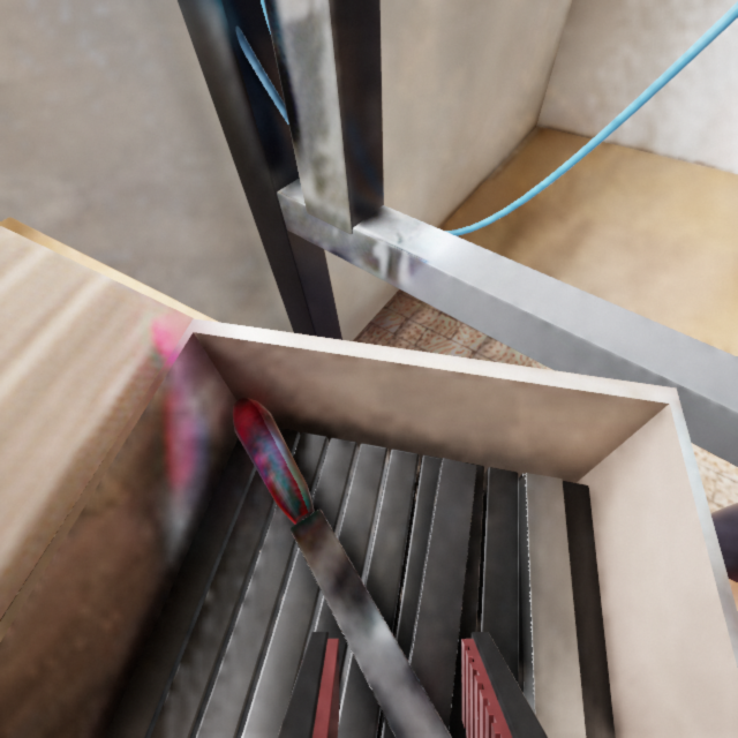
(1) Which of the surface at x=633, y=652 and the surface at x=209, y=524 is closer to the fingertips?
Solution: The surface at x=633, y=652.
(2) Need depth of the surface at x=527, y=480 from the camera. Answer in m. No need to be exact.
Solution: Approximately 0.15m.
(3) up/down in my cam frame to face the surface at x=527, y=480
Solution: Up.
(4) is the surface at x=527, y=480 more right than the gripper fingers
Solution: Yes.
